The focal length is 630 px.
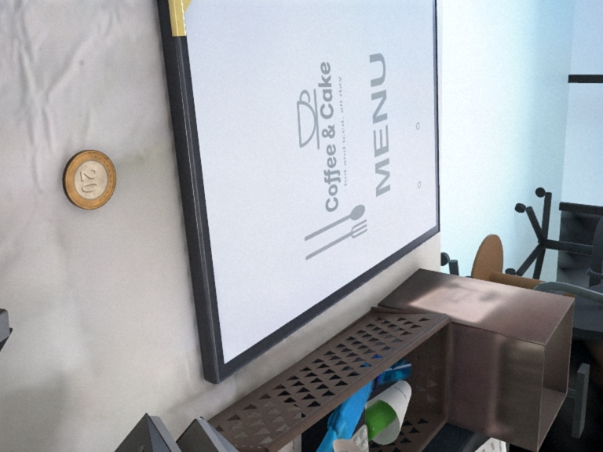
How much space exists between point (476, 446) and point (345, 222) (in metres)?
0.246

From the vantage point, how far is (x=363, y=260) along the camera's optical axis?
0.525m

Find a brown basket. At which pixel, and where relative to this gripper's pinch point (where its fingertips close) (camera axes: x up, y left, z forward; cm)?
[416, 410], offset (-19.9, -18.5, 42.2)

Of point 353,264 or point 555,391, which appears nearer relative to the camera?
point 353,264

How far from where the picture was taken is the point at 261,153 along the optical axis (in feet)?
1.308

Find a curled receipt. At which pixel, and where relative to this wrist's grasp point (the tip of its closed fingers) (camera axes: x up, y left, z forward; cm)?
(349,447), offset (-17.8, -11.1, 26.5)

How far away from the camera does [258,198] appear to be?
403mm

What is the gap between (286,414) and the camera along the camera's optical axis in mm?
400

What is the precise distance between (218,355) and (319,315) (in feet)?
0.354

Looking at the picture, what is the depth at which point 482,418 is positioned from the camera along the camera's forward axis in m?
0.545

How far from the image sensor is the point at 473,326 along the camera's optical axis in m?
0.527

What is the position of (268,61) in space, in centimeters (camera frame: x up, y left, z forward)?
(10.2, 2.1, 39.2)

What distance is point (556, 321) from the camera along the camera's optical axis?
20.53 inches

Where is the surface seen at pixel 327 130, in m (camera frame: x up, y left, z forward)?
(0.069, -0.018, 0.454)

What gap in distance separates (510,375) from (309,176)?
23.9 centimetres

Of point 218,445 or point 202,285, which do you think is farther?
point 202,285

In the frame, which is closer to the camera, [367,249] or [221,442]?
[221,442]

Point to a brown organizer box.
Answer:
(495, 391)

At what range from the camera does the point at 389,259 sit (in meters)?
0.564

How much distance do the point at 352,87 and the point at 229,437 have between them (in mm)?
262

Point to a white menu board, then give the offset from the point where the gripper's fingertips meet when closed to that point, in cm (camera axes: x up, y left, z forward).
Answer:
(319, 101), offset (5.7, -9.2, 28.5)

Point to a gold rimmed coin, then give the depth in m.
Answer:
[82,173], 0.306 m
